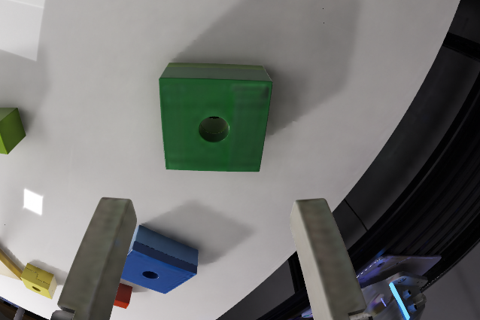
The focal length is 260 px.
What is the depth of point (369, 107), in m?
0.173
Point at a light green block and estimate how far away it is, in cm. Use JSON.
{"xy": [2, 123], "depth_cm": 15.1}
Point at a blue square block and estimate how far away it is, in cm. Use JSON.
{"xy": [169, 272], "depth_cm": 22.3}
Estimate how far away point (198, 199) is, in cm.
21.4
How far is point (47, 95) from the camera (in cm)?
16.6
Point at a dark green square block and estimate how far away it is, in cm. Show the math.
Position in the image: (187, 109)
Endpoints: (161, 118), (267, 121)
Size in the image = √((267 - 161)² + (121 - 118)²) = 106 px
True size ≈ 5.9 cm
Depth = focal length × true size / size in the image = 260 × 5.9 / 106 = 14.5 cm
